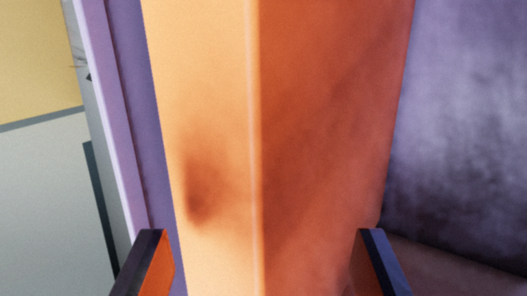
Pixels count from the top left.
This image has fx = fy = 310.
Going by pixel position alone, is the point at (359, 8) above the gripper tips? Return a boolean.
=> True
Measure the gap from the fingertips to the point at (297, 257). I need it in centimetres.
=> 3.2
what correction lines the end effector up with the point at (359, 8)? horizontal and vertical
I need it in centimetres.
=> right: 4.1, up: 6.6
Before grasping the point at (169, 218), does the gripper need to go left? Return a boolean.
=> True
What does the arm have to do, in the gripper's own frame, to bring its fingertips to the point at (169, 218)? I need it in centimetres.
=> left: 4.2, down: 1.9, forward: 2.9
